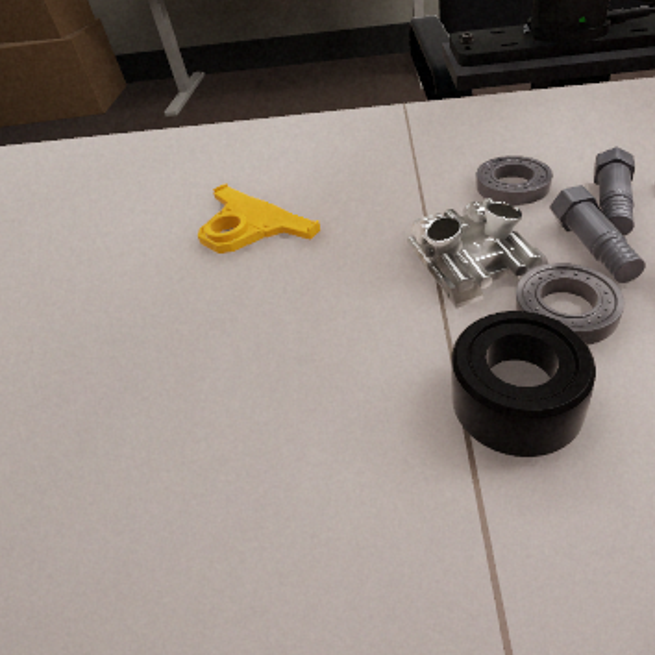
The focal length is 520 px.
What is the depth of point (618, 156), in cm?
26.3
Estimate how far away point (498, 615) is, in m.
0.132
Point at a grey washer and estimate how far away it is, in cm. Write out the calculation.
Position in the image: (531, 189)
Edge pixels: (475, 180), (551, 180)
Size in pixels = 551 - 475 = 76 px
Real size: about 4.0 cm
Distance from the camera = focal length * real size / size in pixels = 520 * 4.0 / 76 = 27.4 cm
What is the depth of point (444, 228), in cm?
23.0
